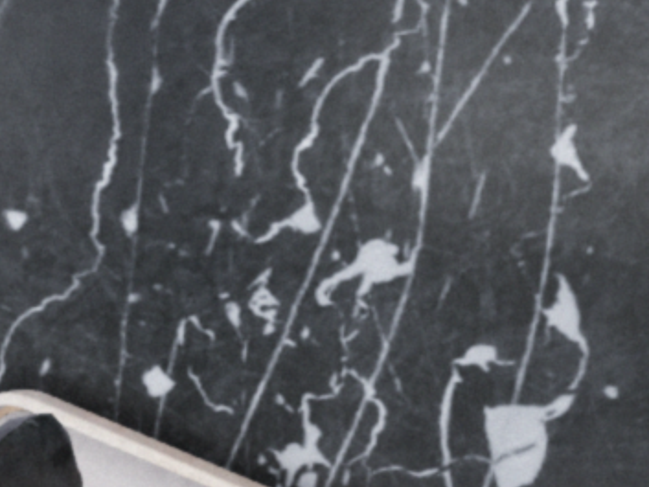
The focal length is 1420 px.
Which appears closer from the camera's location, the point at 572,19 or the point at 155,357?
the point at 572,19

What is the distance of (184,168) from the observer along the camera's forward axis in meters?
0.314

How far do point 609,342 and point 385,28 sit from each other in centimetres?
8.2

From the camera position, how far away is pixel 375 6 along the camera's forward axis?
303mm

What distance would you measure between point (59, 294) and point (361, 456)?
0.252 ft

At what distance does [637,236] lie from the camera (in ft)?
0.953

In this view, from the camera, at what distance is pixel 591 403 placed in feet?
0.962

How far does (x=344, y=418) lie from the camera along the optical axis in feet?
1.004

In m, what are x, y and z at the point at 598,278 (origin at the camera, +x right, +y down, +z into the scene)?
(0.057, 0.007, 0.293)

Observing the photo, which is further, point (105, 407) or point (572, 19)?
point (105, 407)

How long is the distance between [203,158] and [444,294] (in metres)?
0.061

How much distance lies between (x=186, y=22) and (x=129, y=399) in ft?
0.275

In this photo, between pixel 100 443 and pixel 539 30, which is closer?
pixel 539 30

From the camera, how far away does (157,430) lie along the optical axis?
1.037ft

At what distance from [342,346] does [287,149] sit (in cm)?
4.4

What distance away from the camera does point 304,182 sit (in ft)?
1.008

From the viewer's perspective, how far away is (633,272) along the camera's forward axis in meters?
0.291

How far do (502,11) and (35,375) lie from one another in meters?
0.131

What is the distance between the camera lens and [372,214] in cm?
30.4

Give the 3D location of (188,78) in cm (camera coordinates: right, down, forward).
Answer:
(-3.0, -3.6, 31.3)

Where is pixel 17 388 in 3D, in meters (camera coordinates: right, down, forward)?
(-0.069, 0.033, 0.324)
